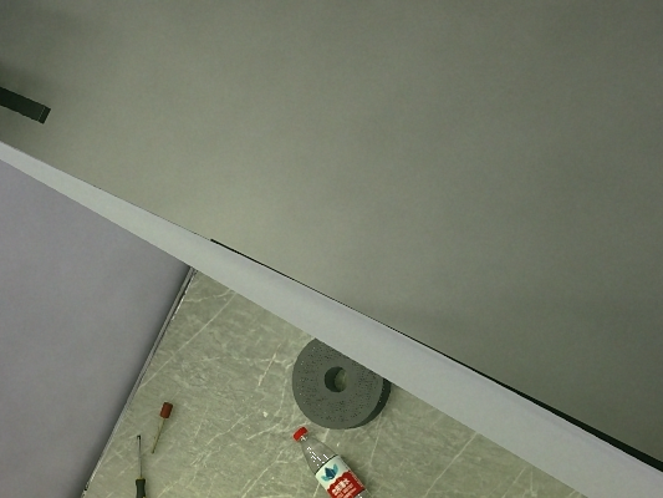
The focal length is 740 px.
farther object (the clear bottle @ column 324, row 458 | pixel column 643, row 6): Pixel column 643, row 6.
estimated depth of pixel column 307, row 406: 1.5 m.
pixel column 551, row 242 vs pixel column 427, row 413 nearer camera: Pixel column 427, row 413.
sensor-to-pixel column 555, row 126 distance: 2.3 m.
